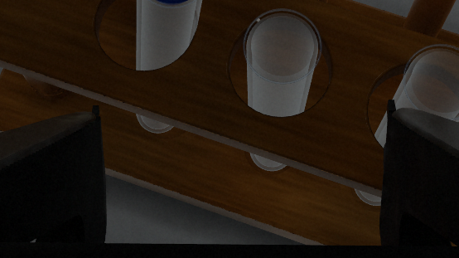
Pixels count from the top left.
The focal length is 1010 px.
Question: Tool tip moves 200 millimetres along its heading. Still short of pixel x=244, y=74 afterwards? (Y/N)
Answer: N

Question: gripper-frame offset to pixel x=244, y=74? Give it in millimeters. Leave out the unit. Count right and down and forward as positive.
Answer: 1, 47, 134

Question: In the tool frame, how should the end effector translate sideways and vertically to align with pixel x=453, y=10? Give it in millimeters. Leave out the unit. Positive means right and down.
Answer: 63, 37

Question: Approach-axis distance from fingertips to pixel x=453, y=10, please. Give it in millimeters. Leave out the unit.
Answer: 159

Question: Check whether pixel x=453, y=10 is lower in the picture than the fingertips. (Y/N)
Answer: N

